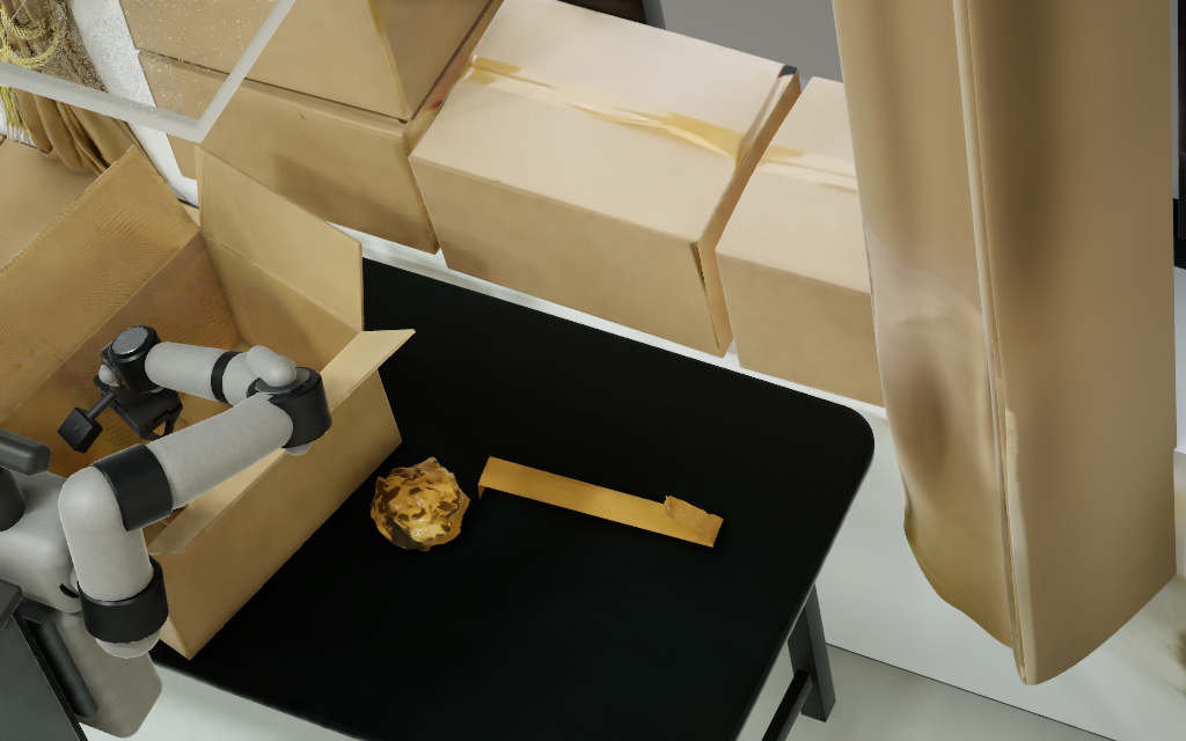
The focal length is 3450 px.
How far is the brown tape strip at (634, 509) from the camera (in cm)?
452.0
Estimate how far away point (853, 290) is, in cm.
416.0
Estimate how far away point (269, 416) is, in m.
3.869
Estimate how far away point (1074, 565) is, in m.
4.226
